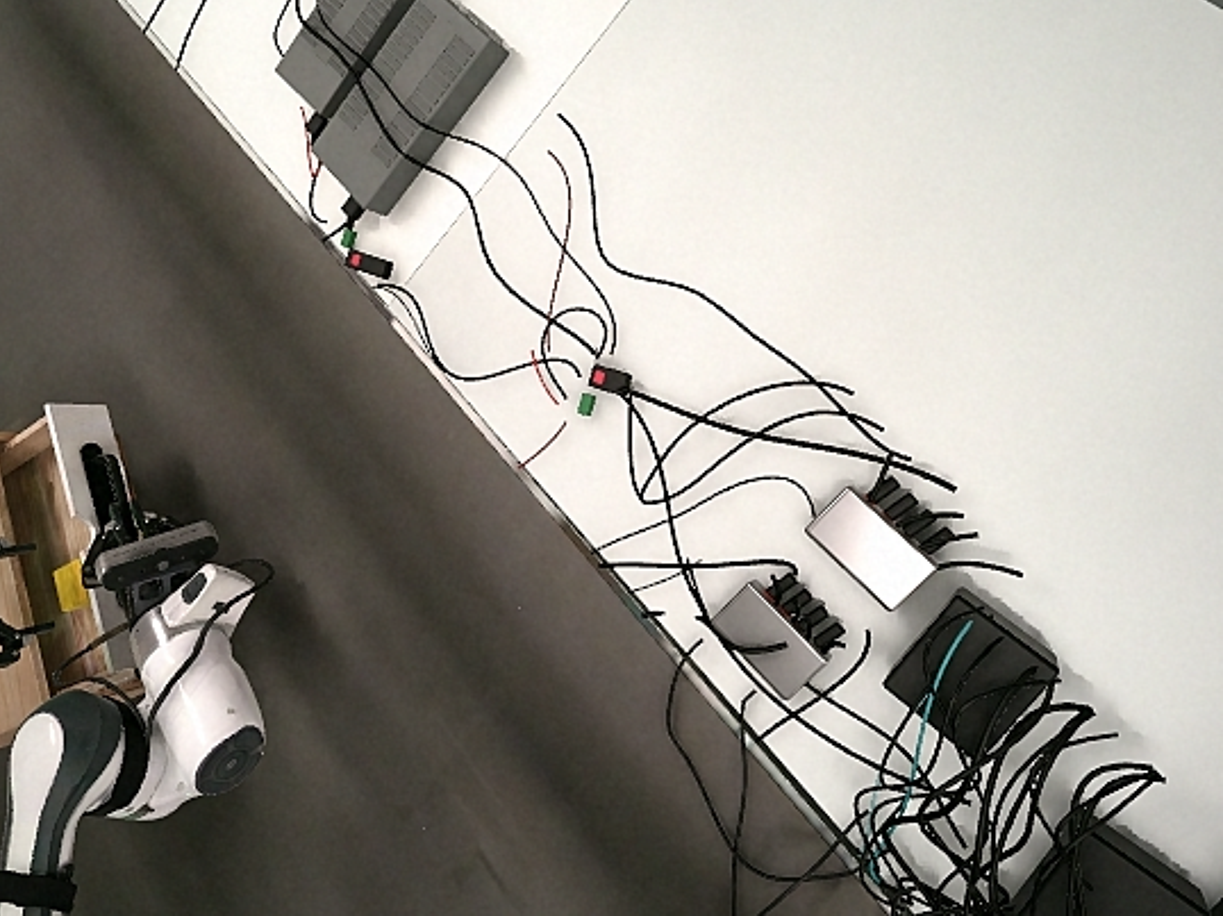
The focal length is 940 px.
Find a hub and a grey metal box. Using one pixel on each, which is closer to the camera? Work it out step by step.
Hub: pixel (746, 628), depth ≈ 87.1 cm
Grey metal box: pixel (419, 64), depth ≈ 106.4 cm
Comparison: 87.1 < 106.4
Answer: hub
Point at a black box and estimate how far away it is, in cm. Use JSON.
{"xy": [1014, 644], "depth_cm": 73.5}
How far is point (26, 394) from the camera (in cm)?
143.7
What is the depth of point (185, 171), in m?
1.300
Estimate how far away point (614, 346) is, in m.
0.966
